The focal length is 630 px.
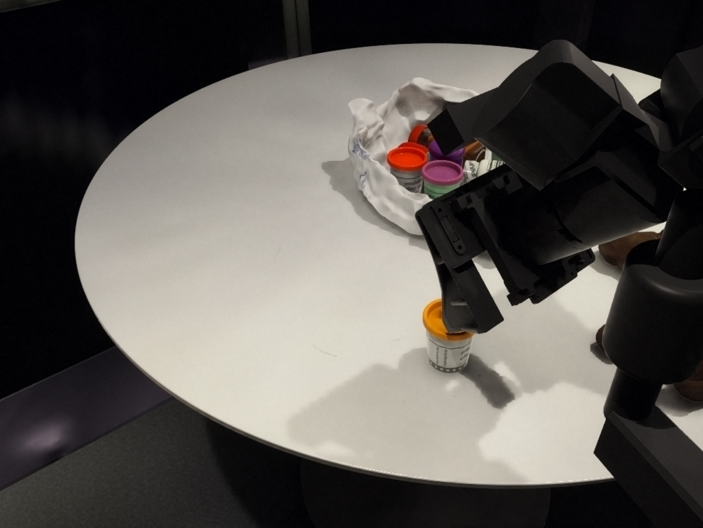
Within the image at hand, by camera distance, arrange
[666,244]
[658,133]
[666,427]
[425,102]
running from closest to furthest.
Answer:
[666,244], [666,427], [658,133], [425,102]

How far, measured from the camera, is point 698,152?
1.041 feet

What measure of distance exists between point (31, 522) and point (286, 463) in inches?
20.58

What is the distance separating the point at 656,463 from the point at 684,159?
194 mm

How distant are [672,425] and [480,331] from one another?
25.2cm

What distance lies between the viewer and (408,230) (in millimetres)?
748

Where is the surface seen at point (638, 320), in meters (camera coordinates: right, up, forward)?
(0.079, -0.016, 0.174)

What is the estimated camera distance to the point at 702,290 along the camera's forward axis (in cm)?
16.3

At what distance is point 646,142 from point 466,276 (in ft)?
0.483

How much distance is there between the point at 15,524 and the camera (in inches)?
50.00

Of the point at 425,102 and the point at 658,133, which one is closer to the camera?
the point at 658,133

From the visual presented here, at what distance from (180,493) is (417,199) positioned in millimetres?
895

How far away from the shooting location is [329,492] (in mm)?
1282

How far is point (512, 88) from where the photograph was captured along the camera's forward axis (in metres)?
0.364

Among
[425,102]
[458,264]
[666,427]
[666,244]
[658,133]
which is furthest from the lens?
[425,102]

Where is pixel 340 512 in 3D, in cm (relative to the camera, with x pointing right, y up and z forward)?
(-2.1, -49.2, 124.7)

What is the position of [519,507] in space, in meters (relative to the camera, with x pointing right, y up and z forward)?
(0.332, -0.481, 1.247)

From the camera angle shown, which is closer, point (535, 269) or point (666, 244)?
point (666, 244)

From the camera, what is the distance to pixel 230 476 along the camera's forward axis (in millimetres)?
1340

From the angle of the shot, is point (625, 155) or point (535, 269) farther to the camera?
point (535, 269)

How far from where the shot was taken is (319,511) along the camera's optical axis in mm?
1252

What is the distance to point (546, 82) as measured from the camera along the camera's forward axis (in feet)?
1.114

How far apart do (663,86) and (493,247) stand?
144mm
